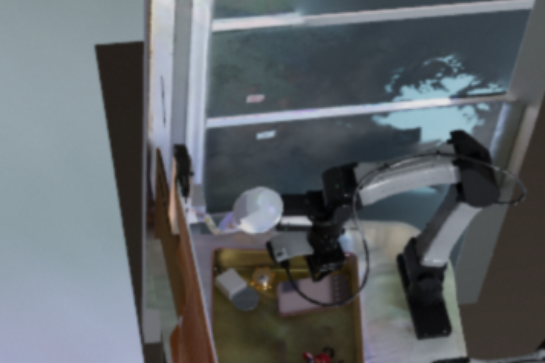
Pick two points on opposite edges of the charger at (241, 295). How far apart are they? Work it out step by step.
Actual size ≈ 9.5 cm
Endpoints: (220, 274), (253, 307)
Size in pixels = √((253 − 220)² + (307 − 274)²) = 47 px
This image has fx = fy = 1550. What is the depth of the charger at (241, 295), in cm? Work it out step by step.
Depth = focal length × actual size ÷ size in pixels = 1550 × 9.5 ÷ 47 = 313.3 cm
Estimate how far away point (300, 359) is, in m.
2.979
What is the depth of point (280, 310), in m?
3.027
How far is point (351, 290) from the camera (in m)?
3.080
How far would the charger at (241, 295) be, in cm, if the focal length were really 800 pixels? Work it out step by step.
Depth = focal length × actual size ÷ size in pixels = 800 × 9.5 ÷ 47 = 161.7 cm
